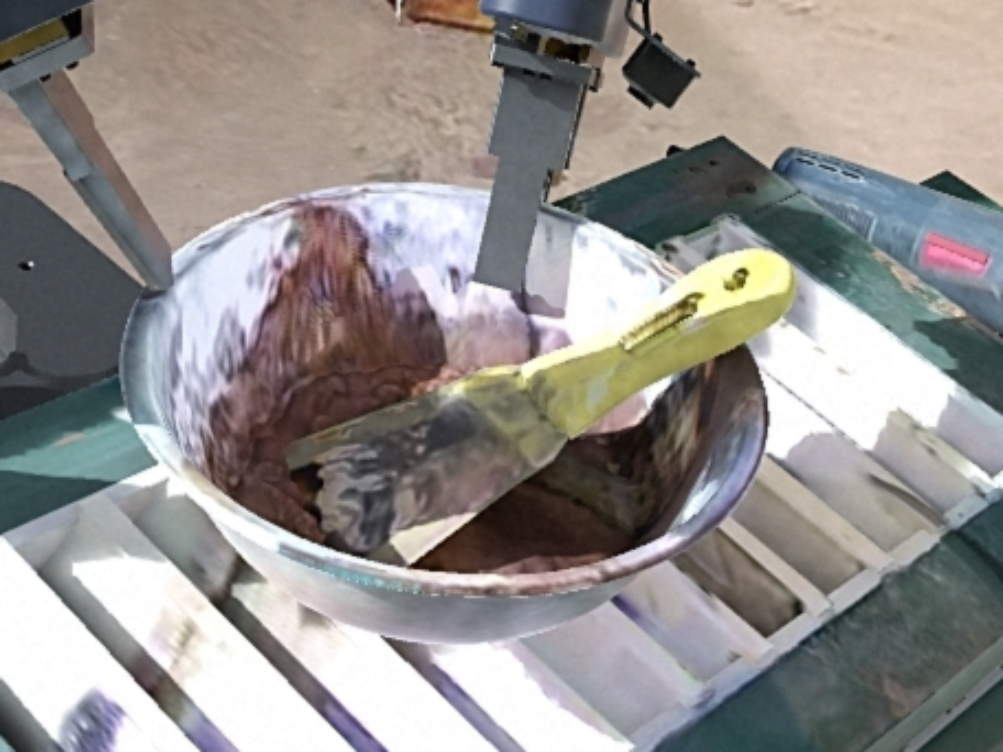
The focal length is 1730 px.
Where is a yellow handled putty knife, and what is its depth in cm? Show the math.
Position in the image: (517, 423)
Edges: (316, 518), (780, 317)
Apparent size = √((780 - 316)² + (518 - 317)²) = 506 px
Physical size ≈ 17.8 cm
Distance from the camera = focal length · physical size / apparent size = 1730 · 17.8 / 506 = 60.9 cm
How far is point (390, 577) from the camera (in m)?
0.504
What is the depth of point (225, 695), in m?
0.631
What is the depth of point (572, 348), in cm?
62.2
